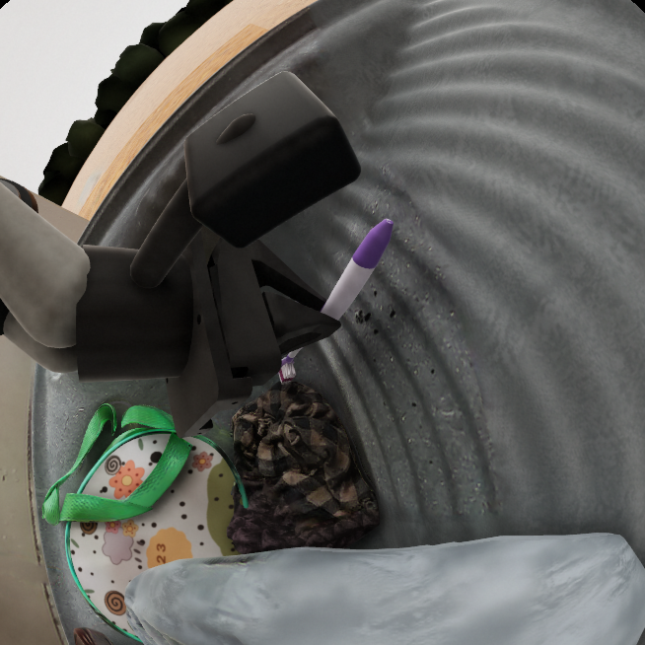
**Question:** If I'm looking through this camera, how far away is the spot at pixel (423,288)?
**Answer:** About 15.4 cm

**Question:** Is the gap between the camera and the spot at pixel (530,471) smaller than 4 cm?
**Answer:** Nope

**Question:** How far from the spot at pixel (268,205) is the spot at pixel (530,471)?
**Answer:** About 13.8 cm

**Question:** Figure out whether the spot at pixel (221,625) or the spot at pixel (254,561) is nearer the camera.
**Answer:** The spot at pixel (221,625)

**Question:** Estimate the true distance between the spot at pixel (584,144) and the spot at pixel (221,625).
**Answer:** About 22.3 cm

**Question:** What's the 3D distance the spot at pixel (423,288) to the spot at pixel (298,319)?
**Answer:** About 6.6 cm

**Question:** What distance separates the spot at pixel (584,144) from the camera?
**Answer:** About 7.6 cm

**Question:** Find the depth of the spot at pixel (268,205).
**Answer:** About 7.3 cm

